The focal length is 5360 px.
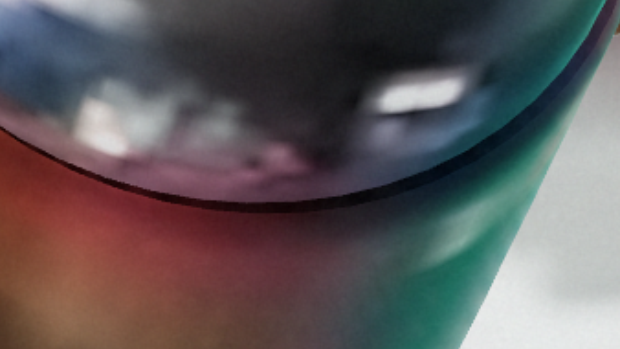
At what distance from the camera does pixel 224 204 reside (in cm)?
52.7

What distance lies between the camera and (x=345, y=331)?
558mm

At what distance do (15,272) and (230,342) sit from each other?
0.024 metres

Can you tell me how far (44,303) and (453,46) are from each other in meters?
0.058

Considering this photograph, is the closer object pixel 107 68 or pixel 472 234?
pixel 107 68

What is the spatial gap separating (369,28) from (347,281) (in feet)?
0.131

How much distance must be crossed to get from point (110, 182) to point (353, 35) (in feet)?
0.100

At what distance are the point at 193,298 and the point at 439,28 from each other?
4.4 cm

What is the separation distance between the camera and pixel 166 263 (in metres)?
0.536

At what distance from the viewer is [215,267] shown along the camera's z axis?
0.536 metres

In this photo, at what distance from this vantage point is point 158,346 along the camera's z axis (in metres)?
0.553

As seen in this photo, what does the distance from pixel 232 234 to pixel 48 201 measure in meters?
0.019

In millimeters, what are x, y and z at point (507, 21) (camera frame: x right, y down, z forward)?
(19, -15, 522)

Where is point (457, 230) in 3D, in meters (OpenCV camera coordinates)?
(0.015, 0.006, 0.548)

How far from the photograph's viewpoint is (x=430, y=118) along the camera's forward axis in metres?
0.523

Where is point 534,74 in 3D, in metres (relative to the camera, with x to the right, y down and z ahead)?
(0.022, -0.010, 0.530)

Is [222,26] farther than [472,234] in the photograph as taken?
No

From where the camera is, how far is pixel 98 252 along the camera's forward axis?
537 mm

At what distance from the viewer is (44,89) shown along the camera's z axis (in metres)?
0.518

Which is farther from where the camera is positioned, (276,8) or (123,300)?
(123,300)

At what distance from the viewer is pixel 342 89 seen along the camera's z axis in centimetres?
51.6
